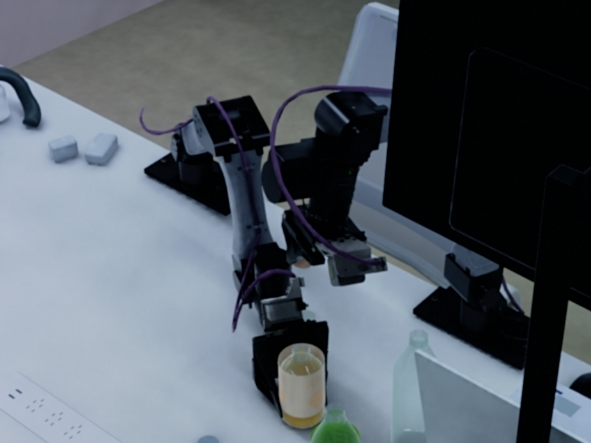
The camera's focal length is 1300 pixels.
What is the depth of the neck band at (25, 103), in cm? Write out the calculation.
Actual size ≈ 12.9 cm
Endpoints: (6, 67), (37, 126)
Size in the image = √((37 - 6)² + (126 - 67)²) = 67 px
Distance = focal length · actual size / size in the image = 1300 · 12.9 / 67 = 250.3 cm
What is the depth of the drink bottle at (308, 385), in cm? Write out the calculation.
Actual size ≈ 6.6 cm
Endpoints: (279, 386), (325, 385)
Size in the image = √((325 - 279)² + (386 - 385)²) = 46 px
Distance = focal length · actual size / size in the image = 1300 · 6.6 / 46 = 186.5 cm
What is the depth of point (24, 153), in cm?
247.7
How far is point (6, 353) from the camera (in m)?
2.045
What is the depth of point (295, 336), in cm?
192.4
